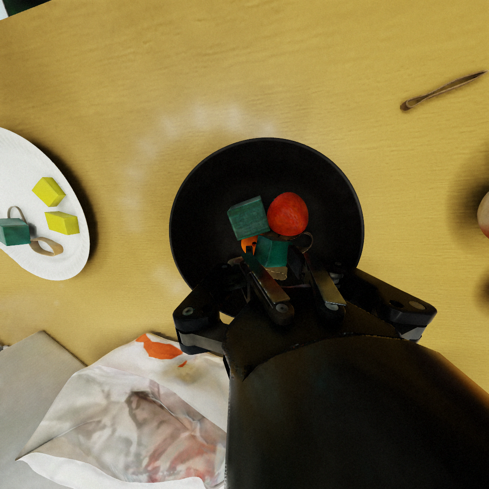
**Question:** How far ahead, along the approach direction, is the brown ring at [35, 246] from the gripper fingers?
**Answer:** 8.2 centimetres

**Question:** Which way is the brown ring at [35, 246] from the fingertips, left or right, and how far?
**Answer:** left 38.9 centimetres

**Question:** Is the yellow block at [49, 188] located at the right of the gripper, in this picture?
**Answer:** no

**Question:** The spot at [488, 99] or the spot at [175, 279] — which is the hand nearer to?
**Answer:** the spot at [175, 279]

**Question:** Say whether I should move up or down, in my camera's view, to point at the yellow block at [49, 188].
**Answer:** up

